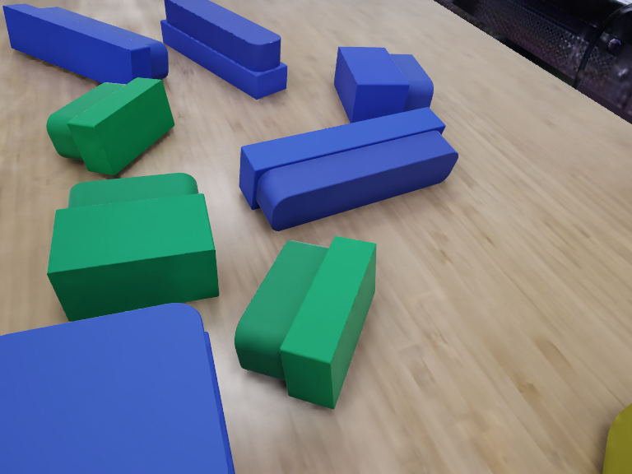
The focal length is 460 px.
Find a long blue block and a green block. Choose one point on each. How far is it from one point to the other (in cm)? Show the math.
Long blue block: at (205, 33), depth ≈ 36.1 cm
Green block: at (173, 261), depth ≈ 19.1 cm
Offset in the image plane ≈ 17.1 cm
Depth offset = 36.1 − 19.1 = 17.0 cm
Distance = √(offset in the image plane² + depth offset²) = √(17.1² + 17.0²) = 24.1 cm
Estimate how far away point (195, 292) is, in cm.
20.8
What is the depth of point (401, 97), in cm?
32.8
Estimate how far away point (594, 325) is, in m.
0.22
